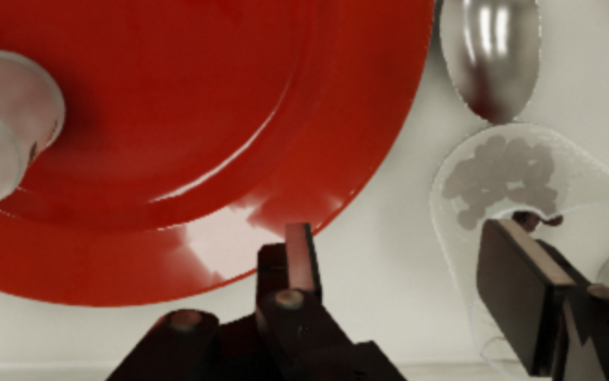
Between pixel 205,367 and pixel 311,10, which is at greater depth?
I'd go with pixel 311,10.
Between pixel 265,341 and the metal spoon located at 506,70, which is at greater depth?
I'd go with the metal spoon located at 506,70.
how far away is the metal spoon located at 506,70 from pixel 346,181
A rough figure will do.
It comes to 3 inches.
Tell me the distance from the viewpoint to pixel 372,11. A rough figure will do.
10 inches, roughly.
